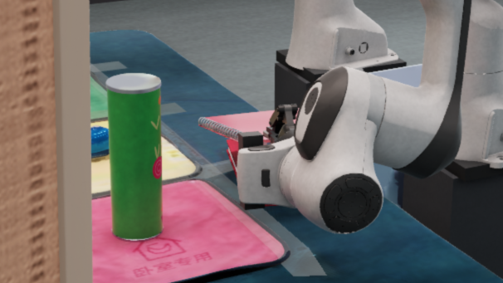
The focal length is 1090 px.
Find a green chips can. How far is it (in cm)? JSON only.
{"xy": [134, 112], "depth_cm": 134.4}
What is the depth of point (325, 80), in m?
1.193
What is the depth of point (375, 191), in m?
1.161
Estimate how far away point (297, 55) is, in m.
2.091
